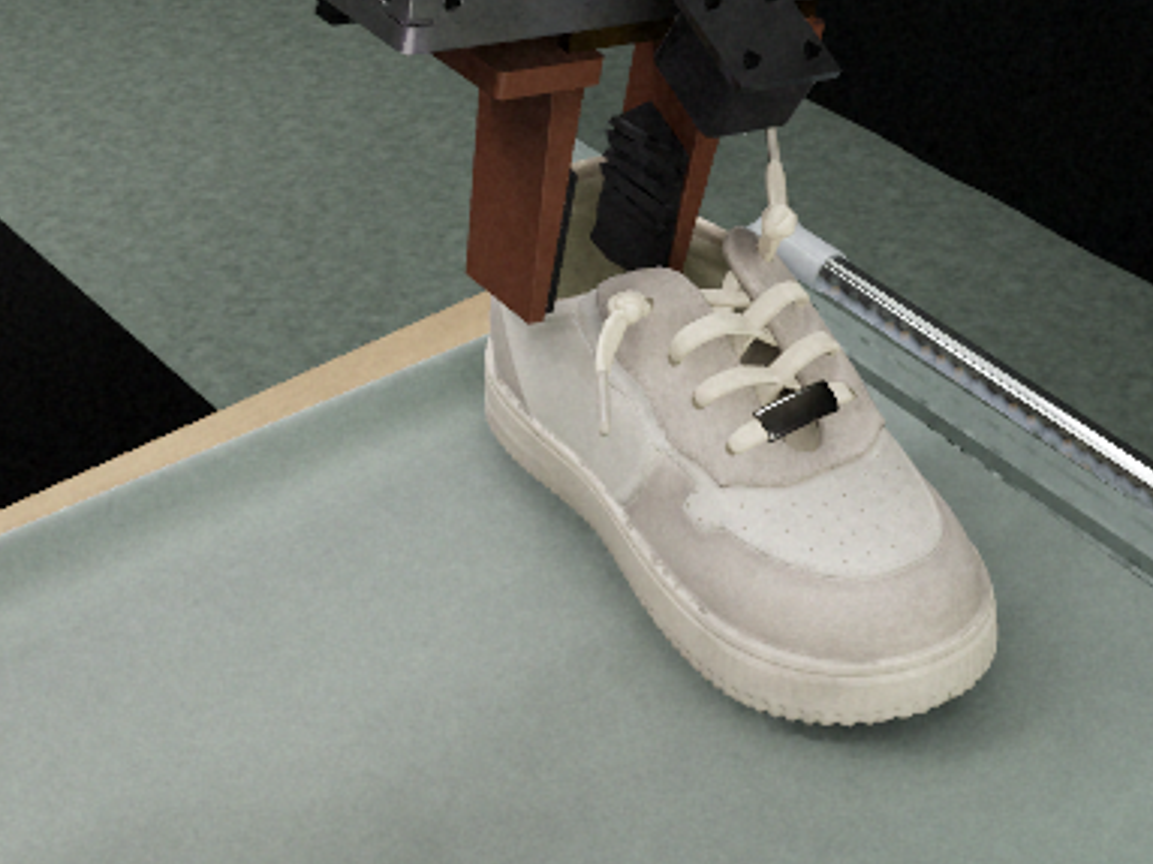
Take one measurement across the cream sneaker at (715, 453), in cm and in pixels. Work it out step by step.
Real size ≈ 7.6 cm
Edge pixels: (583, 517), (863, 383)
Apparent size = √((863 - 583)² + (517 - 383)²) = 310 px
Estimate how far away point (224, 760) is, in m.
0.476
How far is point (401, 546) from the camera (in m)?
0.528
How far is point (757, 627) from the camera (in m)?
0.464
